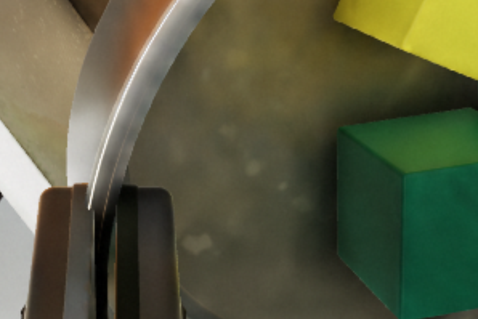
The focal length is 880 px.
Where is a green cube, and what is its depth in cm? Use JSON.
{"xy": [477, 193], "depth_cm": 15.3}
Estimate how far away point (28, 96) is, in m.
0.211
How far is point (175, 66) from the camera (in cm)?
16.9
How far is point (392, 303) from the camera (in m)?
0.162
